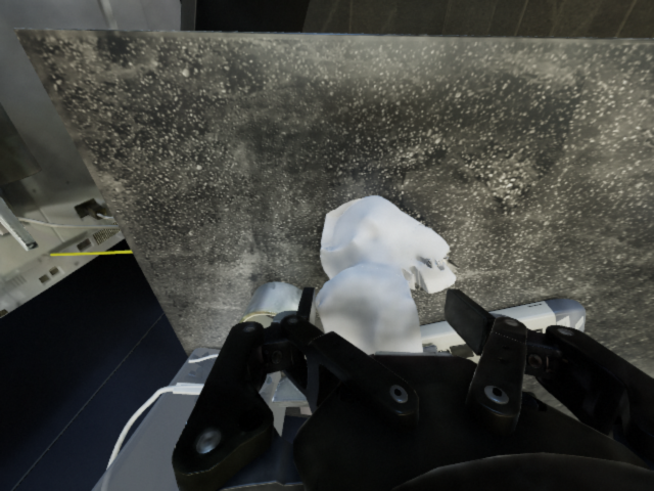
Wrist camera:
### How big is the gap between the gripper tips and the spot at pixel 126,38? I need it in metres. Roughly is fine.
About 0.26m

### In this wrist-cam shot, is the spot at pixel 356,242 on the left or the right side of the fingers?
Left

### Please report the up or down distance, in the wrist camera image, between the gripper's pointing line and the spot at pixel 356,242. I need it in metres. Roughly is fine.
Up 0.03m

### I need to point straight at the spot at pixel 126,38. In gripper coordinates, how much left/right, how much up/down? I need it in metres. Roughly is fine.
Left 0.19m / up 0.18m

